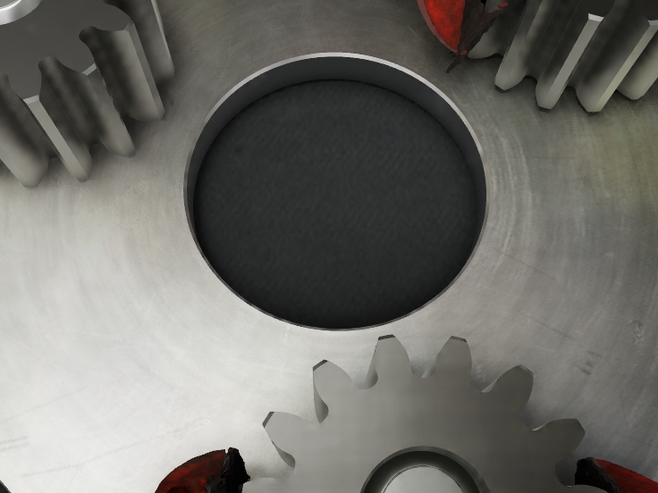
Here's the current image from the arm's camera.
(1) Pixel (621, 49) — depth?
1) 5cm
2) 3cm
3) 12cm
4) 7cm
Solution: 3
(2) Please report the distance between the lens and pixel (127, 330).
1) 24cm
2) 12cm
Solution: 2
(3) Tell me by how much pixel (382, 296) is farther from the camera than pixel (114, 9). Report lengths in centimetres. A rough figure will do.
Solution: 2cm.
(4) How far off is the silver gear @ (463, 430) from whoever took this picture?
1) 3cm
2) 5cm
3) 2cm
4) 9cm
Solution: 4
(5) How far does pixel (116, 112) lie from the point of view of this shot?
1) 11cm
2) 7cm
Solution: 1
(6) how far away is pixel (587, 234) from the camera in this shot
1) 6cm
2) 3cm
3) 12cm
Solution: 3
(7) How far off is pixel (215, 347) from whoever took this picture?
1) 22cm
2) 6cm
3) 12cm
Solution: 3
